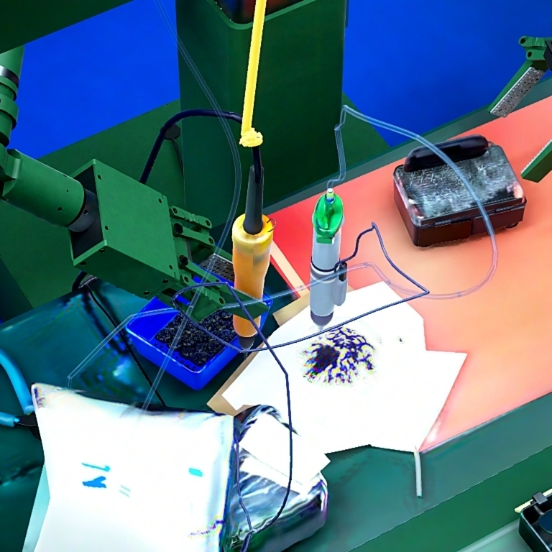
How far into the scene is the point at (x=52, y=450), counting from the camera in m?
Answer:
about 1.80 meters
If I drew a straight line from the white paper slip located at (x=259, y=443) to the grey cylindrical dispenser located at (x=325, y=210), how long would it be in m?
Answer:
about 0.24 meters
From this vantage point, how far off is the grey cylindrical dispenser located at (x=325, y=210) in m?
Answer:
about 1.78 meters
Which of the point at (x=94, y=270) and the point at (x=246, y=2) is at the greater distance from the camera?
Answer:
the point at (x=246, y=2)
